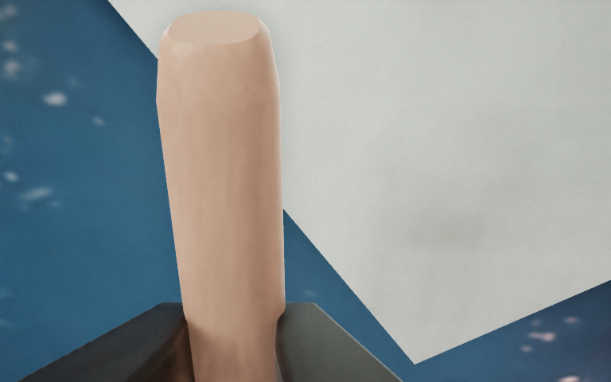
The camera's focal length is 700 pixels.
> Along the viewing direction, how far away is the point at 555,276?
0.10 m
> Calculate the distance from the point at 588,212 to the point at 430,69.
0.03 m
> Estimate the true distance between the point at 555,276 and the point at 570,221.
0.01 m
> Work out how far the point at 581,44 is from the camera's viewpoint.
0.09 m
> depth from camera for the point at 51,5
0.12 m
> please estimate depth for the point at 588,212
0.10 m
> Which of the two, the point at 99,278 or the point at 430,69, is further from the camera?
The point at 99,278
> Depth estimate for the point at 570,221, please.
0.10 m
